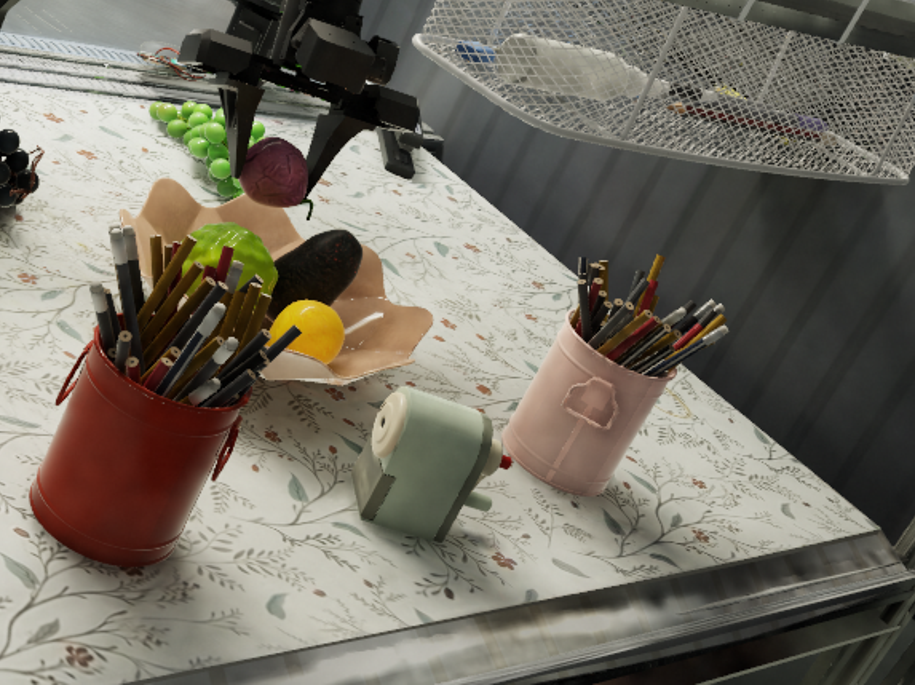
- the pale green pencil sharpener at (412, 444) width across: 85mm
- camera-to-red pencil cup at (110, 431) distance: 901mm
